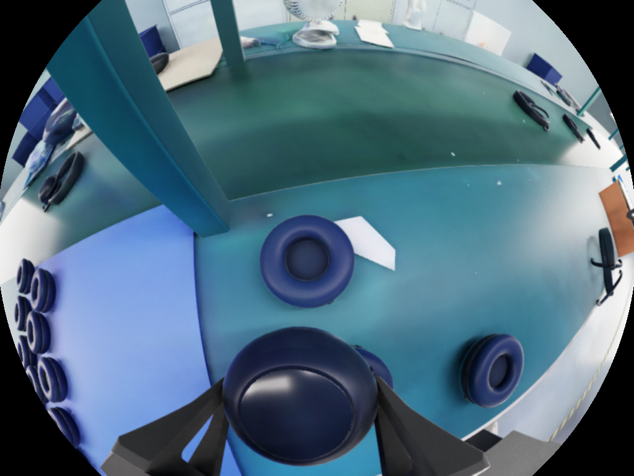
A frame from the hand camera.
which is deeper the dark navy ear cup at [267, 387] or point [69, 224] point [69, 224]
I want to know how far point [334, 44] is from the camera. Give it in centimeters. 39.3 centimeters
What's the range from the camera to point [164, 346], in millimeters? 181 millimeters
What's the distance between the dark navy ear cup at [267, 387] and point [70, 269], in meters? 0.424 meters
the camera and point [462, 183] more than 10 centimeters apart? yes
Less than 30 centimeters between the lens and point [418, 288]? yes
